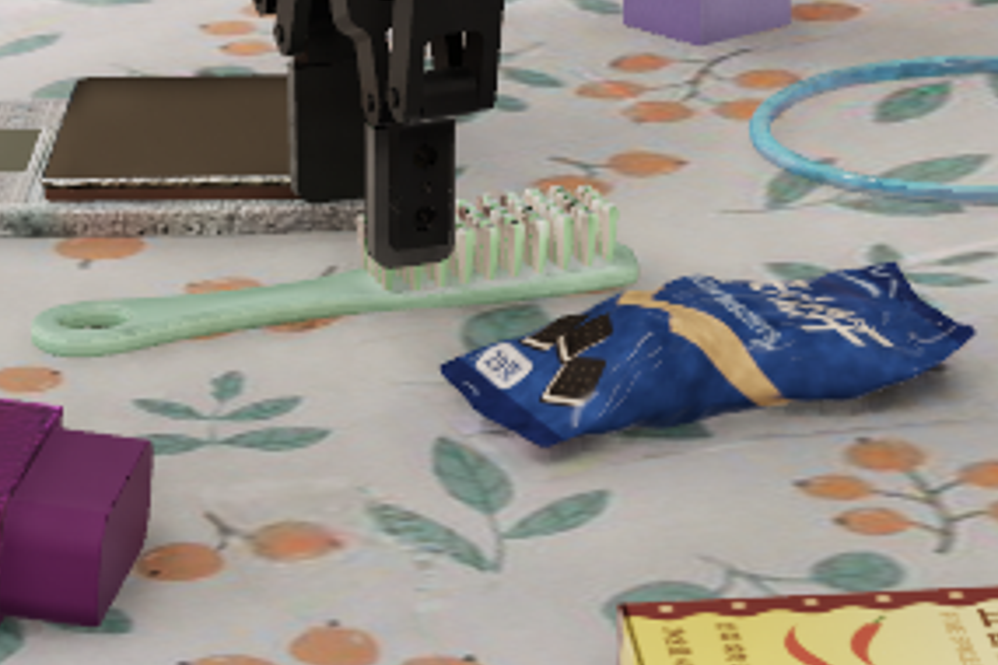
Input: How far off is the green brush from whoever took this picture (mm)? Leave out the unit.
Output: 1208
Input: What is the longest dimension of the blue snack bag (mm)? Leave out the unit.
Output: 120
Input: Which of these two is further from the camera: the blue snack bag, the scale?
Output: scale
